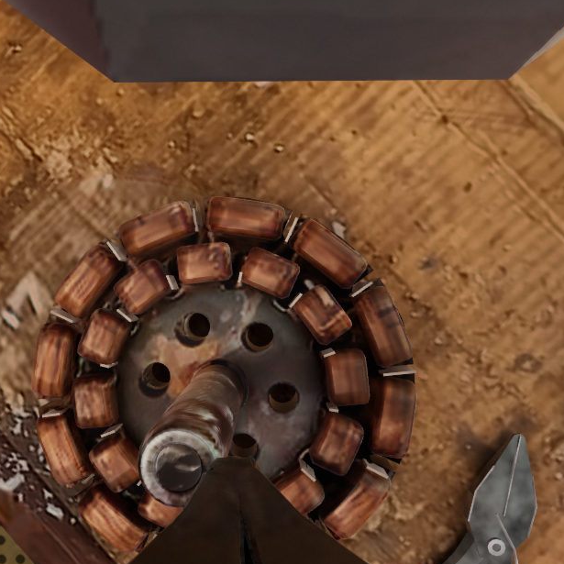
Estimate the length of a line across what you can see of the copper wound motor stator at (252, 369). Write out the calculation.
Real size ≈ 12.5 cm
Endpoints: (31, 383), (412, 360)
Size in the image = √((412 − 31)² + (383 − 360)²) = 382 px
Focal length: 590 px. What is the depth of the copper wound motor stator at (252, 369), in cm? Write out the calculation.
Depth = focal length × real size ÷ size in the image = 590 × 12.5 ÷ 382 = 19.3 cm
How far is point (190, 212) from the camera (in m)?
0.20
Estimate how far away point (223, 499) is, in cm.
8.2
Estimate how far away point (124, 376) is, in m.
0.20
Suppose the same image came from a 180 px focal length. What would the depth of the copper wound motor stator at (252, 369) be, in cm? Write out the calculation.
Depth = focal length × real size ÷ size in the image = 180 × 12.5 ÷ 382 = 5.9 cm
